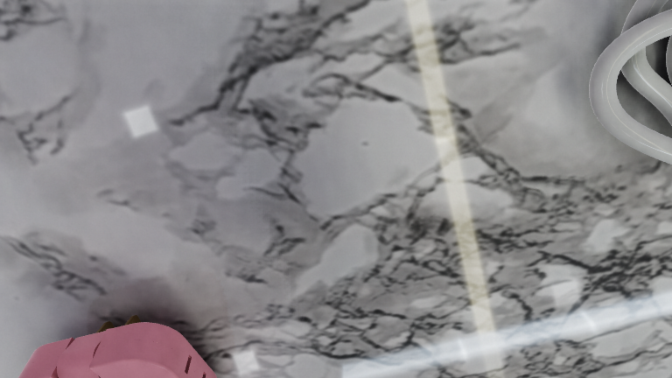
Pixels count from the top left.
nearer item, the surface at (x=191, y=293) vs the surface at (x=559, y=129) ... the surface at (x=559, y=129)
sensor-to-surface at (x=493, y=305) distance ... 17 centimeters
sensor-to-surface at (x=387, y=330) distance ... 18 centimeters
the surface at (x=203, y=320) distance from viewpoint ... 18 centimeters
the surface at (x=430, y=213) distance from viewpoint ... 16 centimeters
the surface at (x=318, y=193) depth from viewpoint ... 16 centimeters
